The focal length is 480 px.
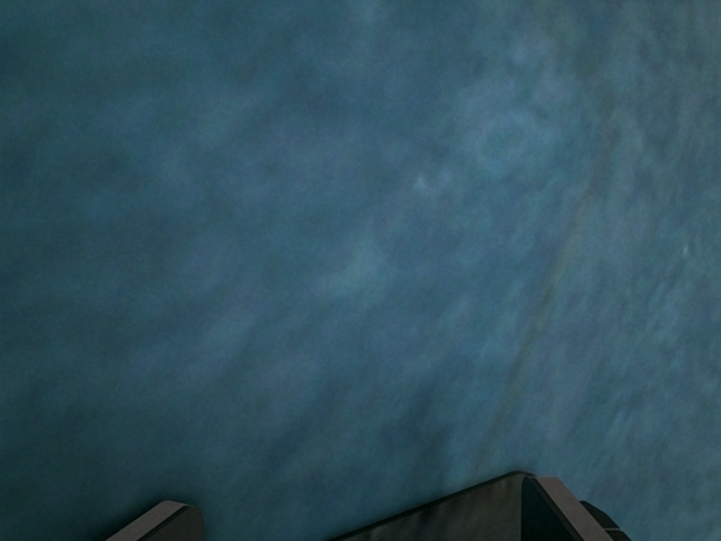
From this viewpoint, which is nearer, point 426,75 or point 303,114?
point 303,114

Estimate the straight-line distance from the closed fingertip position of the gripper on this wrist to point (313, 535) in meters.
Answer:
0.02

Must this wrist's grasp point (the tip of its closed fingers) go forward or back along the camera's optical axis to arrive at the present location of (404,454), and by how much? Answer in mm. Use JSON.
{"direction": "forward", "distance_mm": 24}

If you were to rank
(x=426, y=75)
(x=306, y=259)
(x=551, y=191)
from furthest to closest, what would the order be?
(x=551, y=191)
(x=426, y=75)
(x=306, y=259)

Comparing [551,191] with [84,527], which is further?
[551,191]

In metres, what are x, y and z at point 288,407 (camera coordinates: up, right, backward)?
(-0.033, -0.018, -0.116)

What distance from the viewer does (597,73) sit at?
0.635 feet

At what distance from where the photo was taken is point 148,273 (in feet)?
0.33

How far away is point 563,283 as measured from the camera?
0.18 m

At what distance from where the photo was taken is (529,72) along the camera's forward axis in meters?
0.17

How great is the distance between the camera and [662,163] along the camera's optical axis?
0.22 meters

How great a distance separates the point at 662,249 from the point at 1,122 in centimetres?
24.5

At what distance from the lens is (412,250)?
139mm

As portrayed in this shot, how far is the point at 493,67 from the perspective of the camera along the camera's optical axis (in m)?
0.16

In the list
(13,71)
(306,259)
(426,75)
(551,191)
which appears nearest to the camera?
(13,71)

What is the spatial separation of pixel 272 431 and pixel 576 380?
0.12 meters

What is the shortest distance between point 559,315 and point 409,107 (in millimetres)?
95

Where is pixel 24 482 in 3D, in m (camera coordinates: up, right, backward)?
(-0.039, -0.061, -0.087)

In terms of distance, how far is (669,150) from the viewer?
22.6cm

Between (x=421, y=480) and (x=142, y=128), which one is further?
(x=421, y=480)

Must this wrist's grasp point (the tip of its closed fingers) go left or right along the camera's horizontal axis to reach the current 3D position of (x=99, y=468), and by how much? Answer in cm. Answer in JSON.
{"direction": "left", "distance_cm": 5.1}

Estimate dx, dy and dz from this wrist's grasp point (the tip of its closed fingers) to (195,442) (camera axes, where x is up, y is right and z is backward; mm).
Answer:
(19, -36, 8)

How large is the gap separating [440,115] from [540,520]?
0.362ft

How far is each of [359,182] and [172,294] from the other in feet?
0.18

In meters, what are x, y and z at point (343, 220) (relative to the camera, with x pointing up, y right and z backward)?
(0.013, -0.005, -0.126)

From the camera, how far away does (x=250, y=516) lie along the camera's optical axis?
11.0cm

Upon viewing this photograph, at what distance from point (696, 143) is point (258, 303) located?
9.62 inches
